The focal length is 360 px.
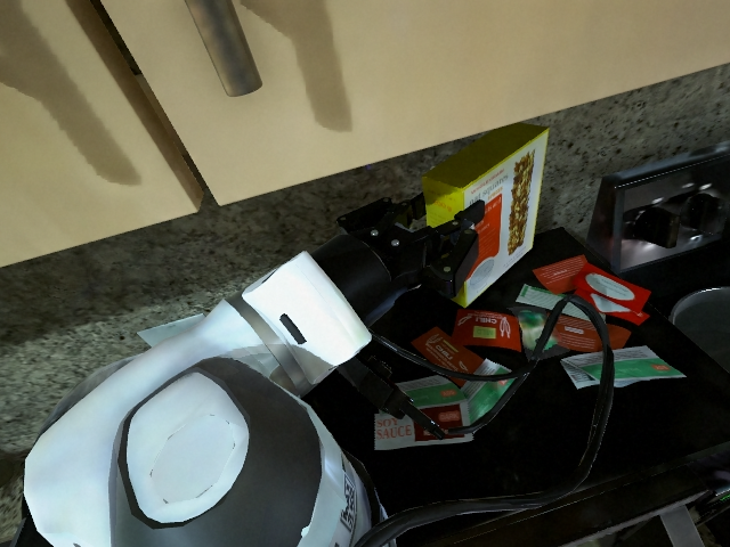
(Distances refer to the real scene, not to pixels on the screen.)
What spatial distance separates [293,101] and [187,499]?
155 mm

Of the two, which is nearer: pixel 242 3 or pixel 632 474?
pixel 242 3

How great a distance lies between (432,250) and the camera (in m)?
0.302

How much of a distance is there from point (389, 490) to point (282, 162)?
303 millimetres

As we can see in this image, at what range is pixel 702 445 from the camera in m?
0.299

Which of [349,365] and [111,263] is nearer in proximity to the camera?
[349,365]

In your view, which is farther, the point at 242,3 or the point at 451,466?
the point at 451,466

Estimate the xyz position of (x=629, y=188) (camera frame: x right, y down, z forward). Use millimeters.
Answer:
(370, -119, 493)

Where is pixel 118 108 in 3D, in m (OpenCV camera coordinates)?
(-0.091, -0.061, 0.135)

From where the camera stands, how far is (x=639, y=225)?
0.503m

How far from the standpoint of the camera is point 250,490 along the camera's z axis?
13.2 centimetres

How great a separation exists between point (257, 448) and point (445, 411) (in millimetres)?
264

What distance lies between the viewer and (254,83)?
4.21 inches

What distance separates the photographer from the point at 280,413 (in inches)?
6.22

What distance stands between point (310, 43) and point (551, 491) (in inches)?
8.71

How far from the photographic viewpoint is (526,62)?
0.487 feet

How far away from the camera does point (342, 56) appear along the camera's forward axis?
136mm
